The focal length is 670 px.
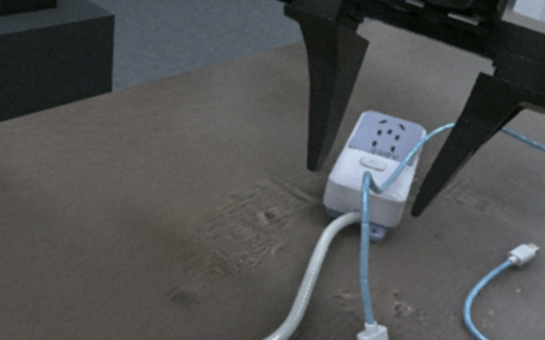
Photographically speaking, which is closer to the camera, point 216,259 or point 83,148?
point 216,259

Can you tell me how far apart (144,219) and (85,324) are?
0.290 feet

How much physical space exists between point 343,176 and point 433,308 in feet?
0.316

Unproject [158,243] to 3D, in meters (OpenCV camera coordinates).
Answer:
(-0.064, 0.042, 0.381)

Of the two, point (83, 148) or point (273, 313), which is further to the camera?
point (83, 148)

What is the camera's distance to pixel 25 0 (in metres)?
0.636

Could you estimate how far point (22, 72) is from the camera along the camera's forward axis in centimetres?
62.5

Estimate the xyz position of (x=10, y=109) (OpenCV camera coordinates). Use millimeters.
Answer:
(-247, -57, 634)

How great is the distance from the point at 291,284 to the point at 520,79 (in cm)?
16.5

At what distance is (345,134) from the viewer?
0.528 meters

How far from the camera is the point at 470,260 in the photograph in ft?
1.357

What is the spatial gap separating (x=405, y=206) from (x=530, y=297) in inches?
3.94

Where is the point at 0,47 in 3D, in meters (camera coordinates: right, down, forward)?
(-0.241, -0.109, 0.596)

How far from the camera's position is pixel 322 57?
0.309 metres

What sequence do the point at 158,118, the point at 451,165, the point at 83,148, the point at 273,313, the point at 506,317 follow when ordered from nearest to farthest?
the point at 451,165 < the point at 273,313 < the point at 506,317 < the point at 83,148 < the point at 158,118

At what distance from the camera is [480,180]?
500 millimetres

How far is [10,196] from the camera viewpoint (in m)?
0.396

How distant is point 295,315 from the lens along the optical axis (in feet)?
1.057

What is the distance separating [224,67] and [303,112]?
3.84 inches

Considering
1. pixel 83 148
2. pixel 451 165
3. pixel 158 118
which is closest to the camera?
pixel 451 165

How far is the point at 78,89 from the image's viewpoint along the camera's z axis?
683mm

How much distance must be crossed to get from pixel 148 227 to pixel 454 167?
0.606ft

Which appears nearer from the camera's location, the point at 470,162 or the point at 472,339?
the point at 472,339
